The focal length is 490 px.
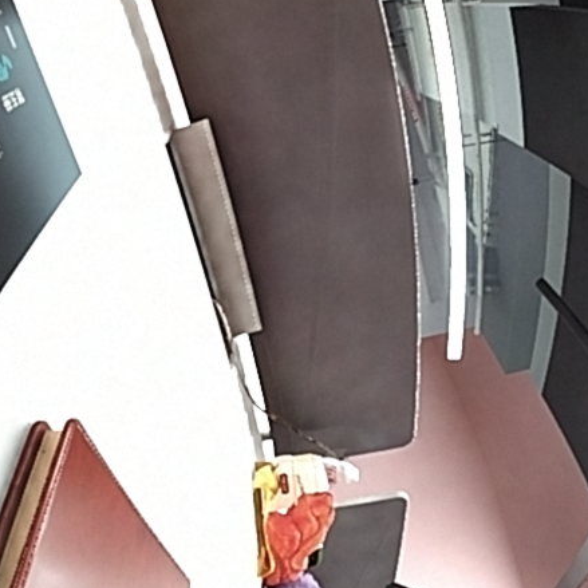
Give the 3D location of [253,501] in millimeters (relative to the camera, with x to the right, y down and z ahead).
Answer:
(-54, 359, 809)

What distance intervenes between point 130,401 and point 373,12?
616 millimetres

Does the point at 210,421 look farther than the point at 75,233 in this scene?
Yes

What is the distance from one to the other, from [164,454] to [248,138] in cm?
49.6

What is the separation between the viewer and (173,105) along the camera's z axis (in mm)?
708

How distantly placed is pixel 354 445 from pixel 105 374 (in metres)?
0.877

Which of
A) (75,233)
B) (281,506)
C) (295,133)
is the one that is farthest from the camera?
(281,506)

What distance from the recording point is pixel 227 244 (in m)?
0.763

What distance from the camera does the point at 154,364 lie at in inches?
15.69

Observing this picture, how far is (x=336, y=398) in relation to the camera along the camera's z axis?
1000mm

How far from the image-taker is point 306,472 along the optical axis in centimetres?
90.0

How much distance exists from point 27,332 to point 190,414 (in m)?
0.302

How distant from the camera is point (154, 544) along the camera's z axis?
0.271 metres

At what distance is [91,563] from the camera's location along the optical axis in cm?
18.9

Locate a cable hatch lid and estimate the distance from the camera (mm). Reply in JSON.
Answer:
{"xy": [243, 320], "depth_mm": 838}

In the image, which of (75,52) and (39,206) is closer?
(39,206)

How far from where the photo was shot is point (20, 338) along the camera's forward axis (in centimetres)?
20.2

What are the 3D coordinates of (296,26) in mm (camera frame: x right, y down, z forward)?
(24, -375, 637)
